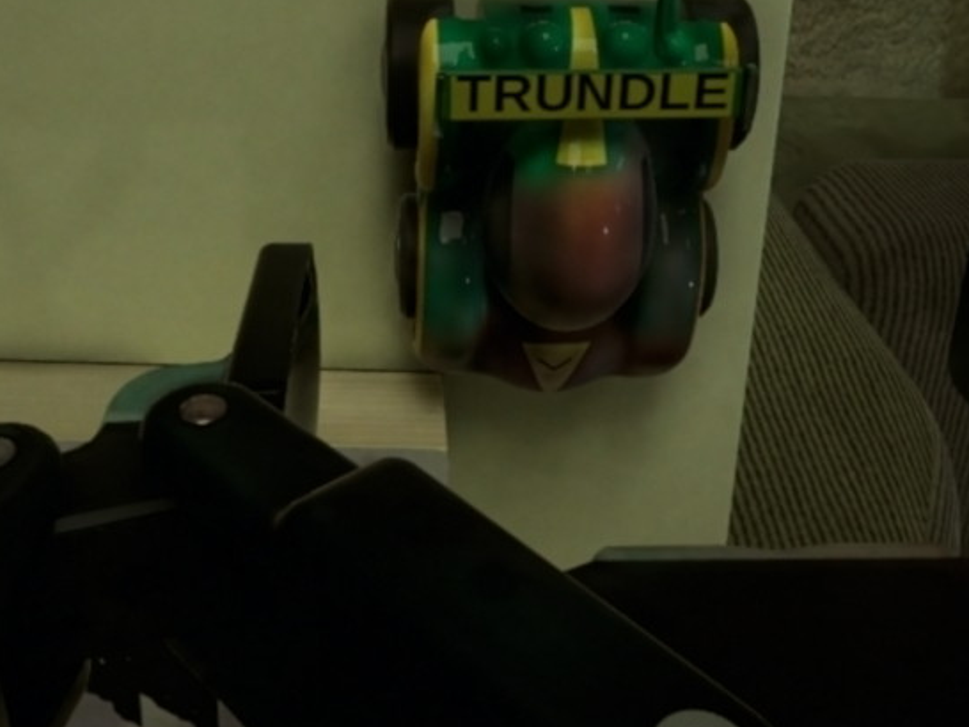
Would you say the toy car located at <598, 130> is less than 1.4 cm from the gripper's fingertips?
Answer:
Nope.
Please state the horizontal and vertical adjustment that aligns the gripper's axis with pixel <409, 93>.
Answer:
Left: 3.1 cm; up: 1.1 cm.
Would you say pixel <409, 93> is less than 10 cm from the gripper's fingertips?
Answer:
Yep.
